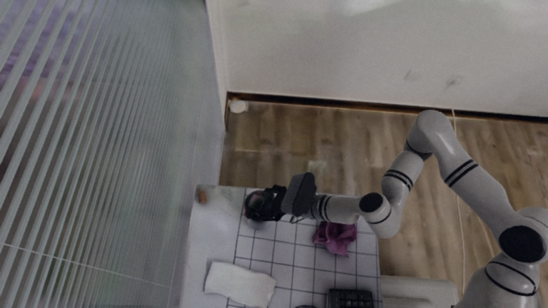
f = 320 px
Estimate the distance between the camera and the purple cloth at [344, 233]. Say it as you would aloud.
One thousand thirty-eight millimetres
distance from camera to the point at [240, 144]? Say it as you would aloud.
Two thousand forty-one millimetres
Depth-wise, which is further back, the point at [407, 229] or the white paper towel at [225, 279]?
The point at [407, 229]
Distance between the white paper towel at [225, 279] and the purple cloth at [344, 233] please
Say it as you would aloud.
Four hundred three millimetres
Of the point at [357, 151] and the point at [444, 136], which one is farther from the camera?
The point at [357, 151]
